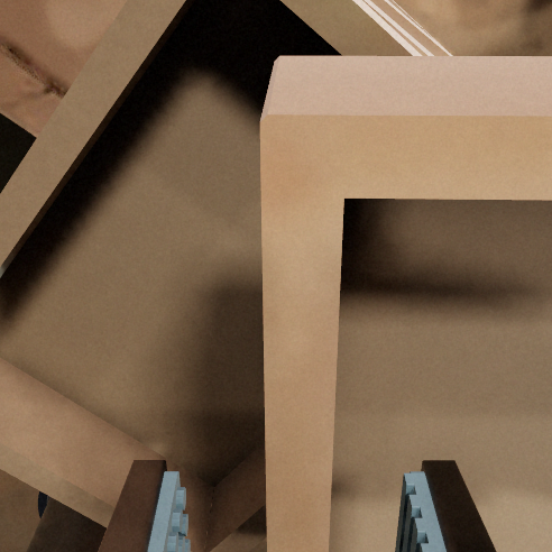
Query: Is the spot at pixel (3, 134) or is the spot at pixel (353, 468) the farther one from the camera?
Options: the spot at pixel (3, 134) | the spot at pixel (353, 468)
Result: the spot at pixel (3, 134)
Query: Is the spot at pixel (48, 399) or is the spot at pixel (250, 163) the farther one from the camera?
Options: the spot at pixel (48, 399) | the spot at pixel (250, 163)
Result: the spot at pixel (48, 399)
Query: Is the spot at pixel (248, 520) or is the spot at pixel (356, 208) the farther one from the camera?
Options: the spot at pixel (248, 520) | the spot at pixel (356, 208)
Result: the spot at pixel (248, 520)
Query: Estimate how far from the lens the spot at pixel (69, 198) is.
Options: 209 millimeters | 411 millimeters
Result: 209 millimeters
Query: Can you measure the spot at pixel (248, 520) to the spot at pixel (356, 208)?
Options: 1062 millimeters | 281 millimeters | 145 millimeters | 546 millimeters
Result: 145 millimeters
